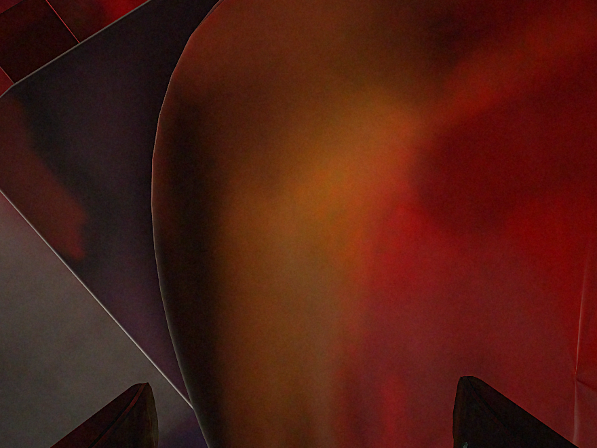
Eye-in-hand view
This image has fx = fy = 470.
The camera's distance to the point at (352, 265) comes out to 16.0 cm.
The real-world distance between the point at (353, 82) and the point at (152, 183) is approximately 7.6 cm.
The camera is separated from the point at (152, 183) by 16.4 cm.
